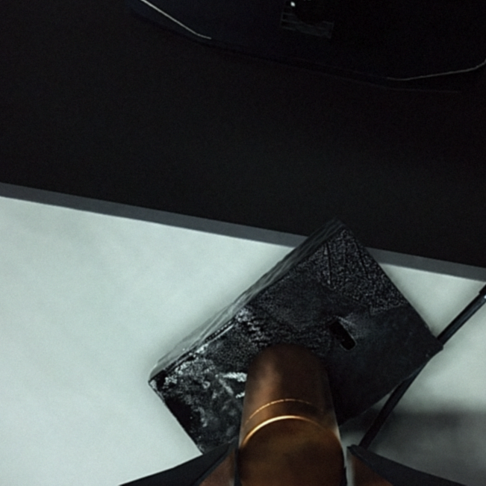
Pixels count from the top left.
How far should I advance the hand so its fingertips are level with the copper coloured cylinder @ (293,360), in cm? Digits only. 3.5
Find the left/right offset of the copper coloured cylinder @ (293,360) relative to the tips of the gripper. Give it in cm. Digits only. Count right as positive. +0.2
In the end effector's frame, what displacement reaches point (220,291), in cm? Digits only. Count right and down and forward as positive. [-2.9, -3.0, +8.5]
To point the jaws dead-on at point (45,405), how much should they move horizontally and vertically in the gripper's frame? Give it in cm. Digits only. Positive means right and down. [-11.0, +2.4]
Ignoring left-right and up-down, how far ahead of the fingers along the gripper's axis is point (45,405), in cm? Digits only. 8.5
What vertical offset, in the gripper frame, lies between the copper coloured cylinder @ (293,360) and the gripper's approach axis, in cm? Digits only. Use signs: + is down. -1.7
